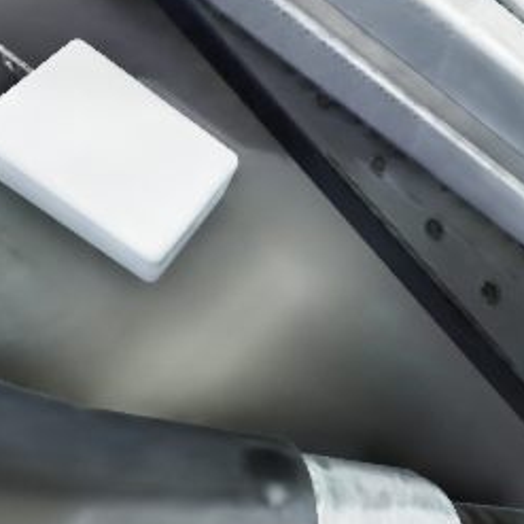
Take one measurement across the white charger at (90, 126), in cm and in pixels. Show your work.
Real size ≈ 3.7 cm
Edges: (34, 203), (129, 75)
Size in pixels = √((129 - 34)² + (203 - 75)²) = 159 px
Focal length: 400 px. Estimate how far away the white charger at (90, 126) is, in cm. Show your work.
Depth = focal length · real size / size in pixels = 400 · 3.7 / 159 = 9.3 cm
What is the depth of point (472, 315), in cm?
11.7
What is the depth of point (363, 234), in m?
0.127
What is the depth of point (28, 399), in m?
0.066
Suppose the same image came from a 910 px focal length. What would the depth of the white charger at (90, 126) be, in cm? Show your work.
Depth = focal length · real size / size in pixels = 910 · 3.7 / 159 = 21.2 cm
